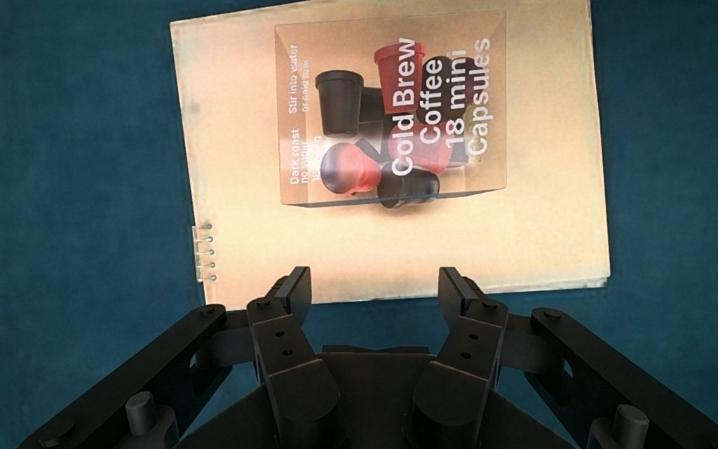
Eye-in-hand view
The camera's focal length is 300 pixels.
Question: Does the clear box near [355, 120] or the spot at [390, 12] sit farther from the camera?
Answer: spot at [390, 12]

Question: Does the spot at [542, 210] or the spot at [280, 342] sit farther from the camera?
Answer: spot at [542, 210]

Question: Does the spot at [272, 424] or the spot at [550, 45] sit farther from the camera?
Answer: spot at [550, 45]

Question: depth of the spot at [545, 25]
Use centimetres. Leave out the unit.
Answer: 20.4

